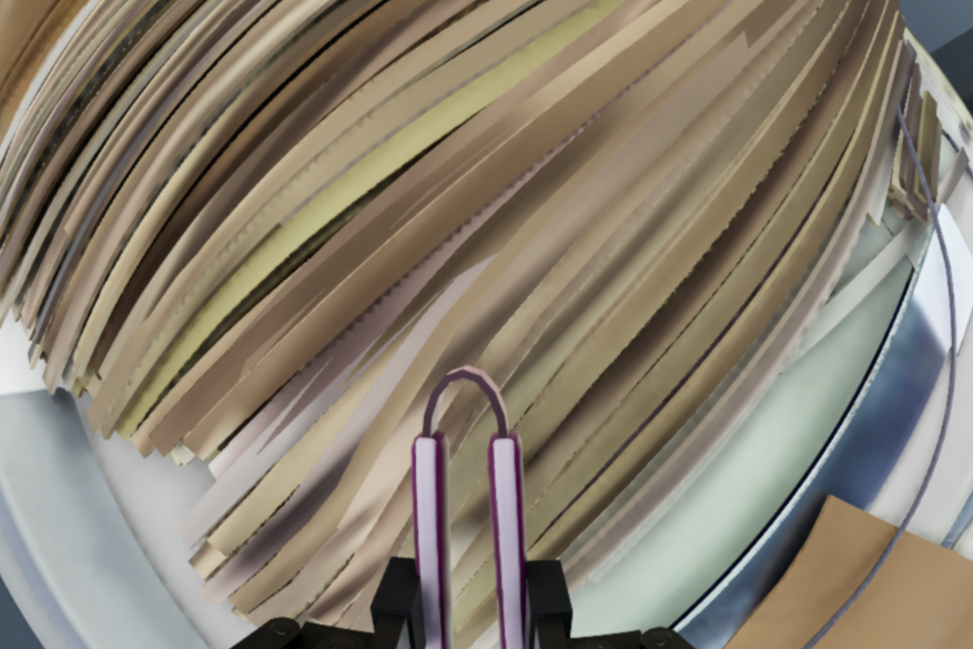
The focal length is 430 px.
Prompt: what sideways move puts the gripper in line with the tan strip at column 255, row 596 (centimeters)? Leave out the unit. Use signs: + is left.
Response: 7.5

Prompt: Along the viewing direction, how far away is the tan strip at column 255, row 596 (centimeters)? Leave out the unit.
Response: 10.1

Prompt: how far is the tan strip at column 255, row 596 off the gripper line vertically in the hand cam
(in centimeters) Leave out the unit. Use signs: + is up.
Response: -3.8

